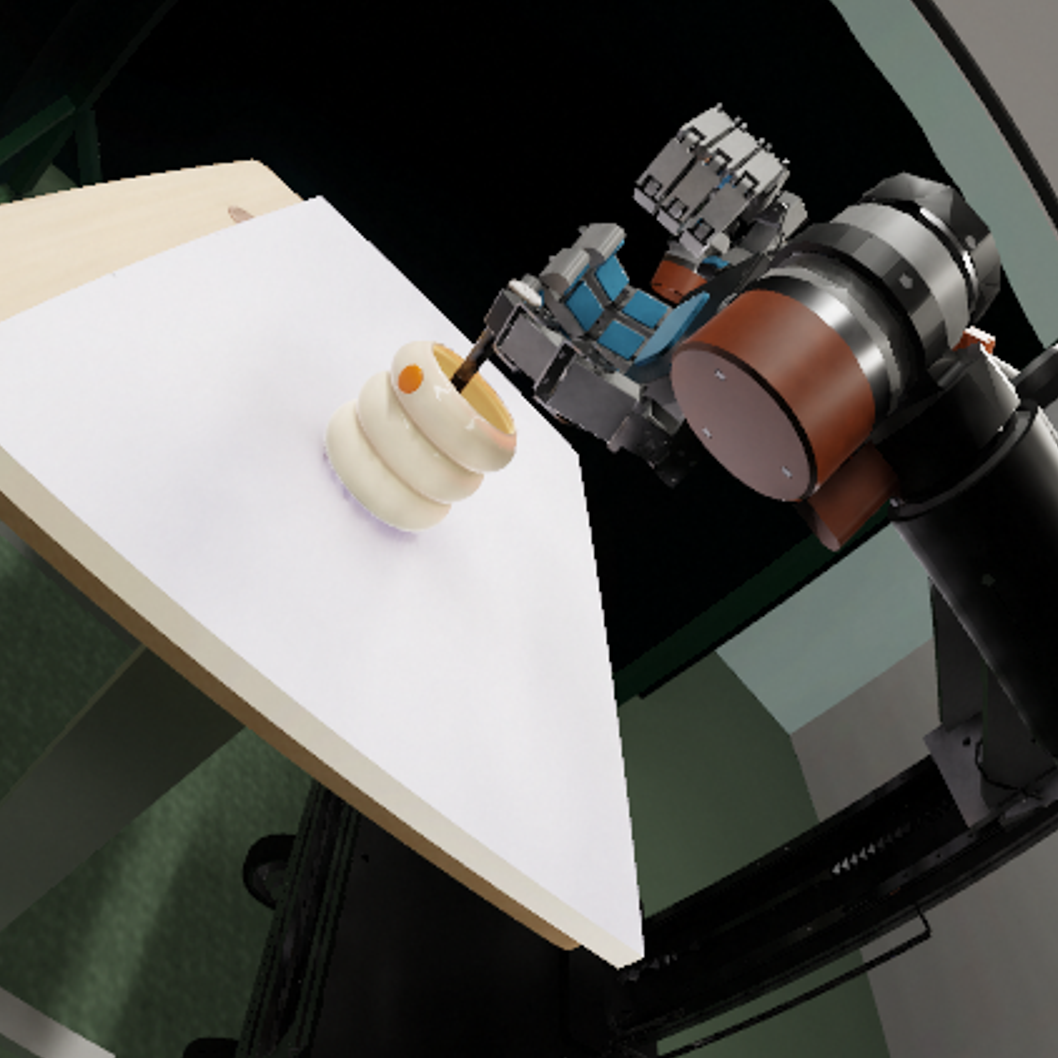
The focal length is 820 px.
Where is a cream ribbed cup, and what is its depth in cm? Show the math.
Location: (392, 429)
Edges: (366, 380), (471, 493)
Size in pixels = √((471 - 366)² + (493 - 380)²) = 154 px
Actual size ≈ 10.1 cm
Distance from the camera = focal length × actual size / size in pixels = 820 × 10.1 / 154 = 53.8 cm
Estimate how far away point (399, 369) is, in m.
0.503
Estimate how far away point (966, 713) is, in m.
0.754
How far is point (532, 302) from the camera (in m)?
0.492
